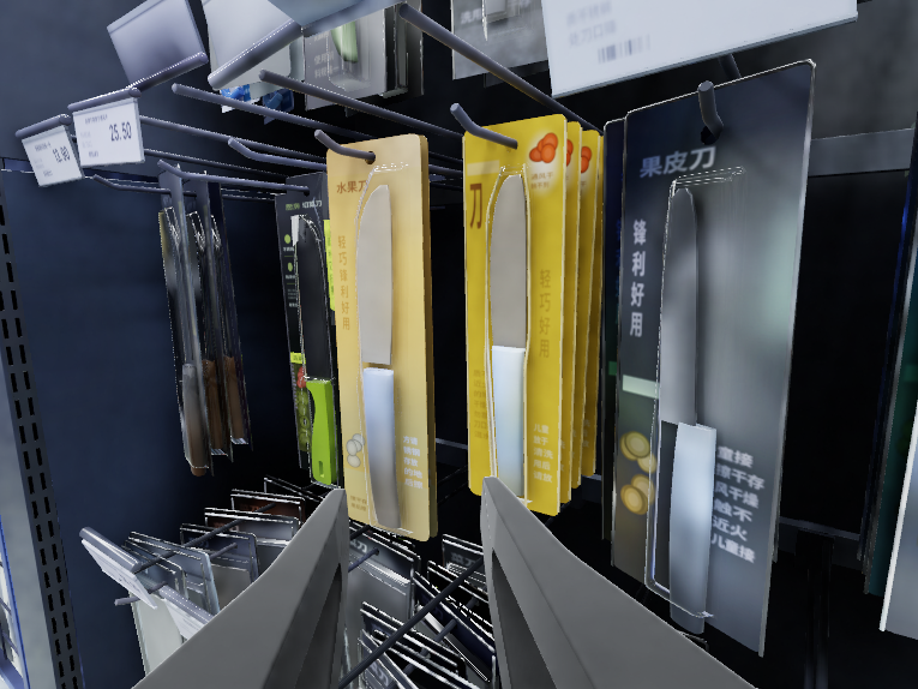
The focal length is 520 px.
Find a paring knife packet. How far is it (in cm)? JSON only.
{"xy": [705, 345], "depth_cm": 23.7}
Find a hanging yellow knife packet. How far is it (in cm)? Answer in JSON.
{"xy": [390, 436], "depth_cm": 35.3}
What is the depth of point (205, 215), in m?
0.518
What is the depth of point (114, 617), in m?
0.566
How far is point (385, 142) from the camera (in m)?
0.334
